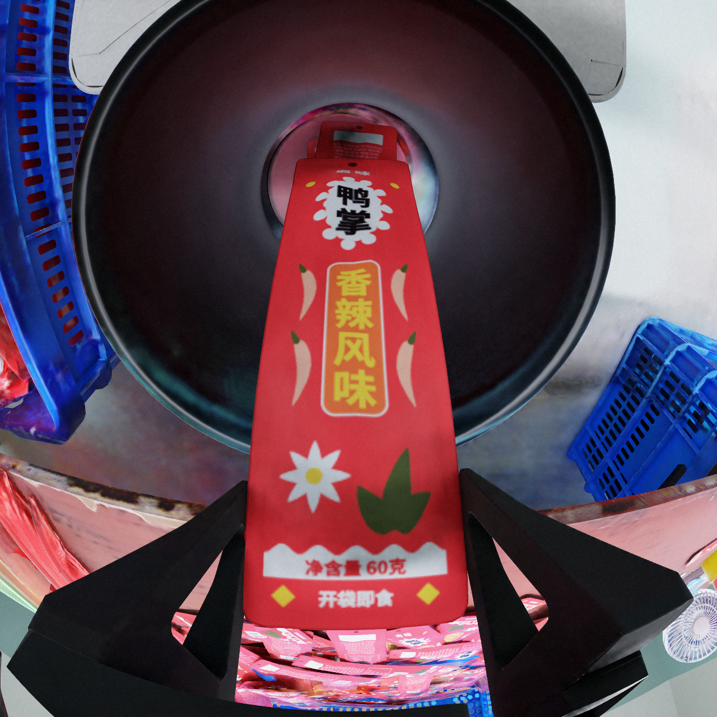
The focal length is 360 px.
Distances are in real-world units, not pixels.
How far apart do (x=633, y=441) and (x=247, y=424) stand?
2.419 ft

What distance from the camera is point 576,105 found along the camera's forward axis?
3.81 inches

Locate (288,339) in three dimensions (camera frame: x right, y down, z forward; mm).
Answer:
(-25, -7, 127)

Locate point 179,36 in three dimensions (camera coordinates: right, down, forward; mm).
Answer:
(-70, -126, 86)

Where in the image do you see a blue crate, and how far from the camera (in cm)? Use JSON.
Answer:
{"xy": [650, 461], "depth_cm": 50.1}

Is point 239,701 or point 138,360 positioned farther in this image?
point 239,701

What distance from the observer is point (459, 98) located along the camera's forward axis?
0.174 metres

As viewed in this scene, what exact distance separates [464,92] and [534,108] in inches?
2.48

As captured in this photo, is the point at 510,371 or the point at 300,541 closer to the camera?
the point at 300,541

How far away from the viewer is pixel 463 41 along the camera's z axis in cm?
10.7

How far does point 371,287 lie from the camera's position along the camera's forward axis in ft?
0.452

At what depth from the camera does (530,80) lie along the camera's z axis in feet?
0.337

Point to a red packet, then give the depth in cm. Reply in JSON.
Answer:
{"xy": [320, 530], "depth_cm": 9.2}

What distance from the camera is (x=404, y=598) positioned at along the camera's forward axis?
8.9 centimetres

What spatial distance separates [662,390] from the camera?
52.2 cm

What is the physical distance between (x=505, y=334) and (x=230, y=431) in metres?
0.165

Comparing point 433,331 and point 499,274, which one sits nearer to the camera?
point 433,331

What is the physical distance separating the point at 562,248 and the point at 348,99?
270mm

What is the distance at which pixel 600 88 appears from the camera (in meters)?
0.190
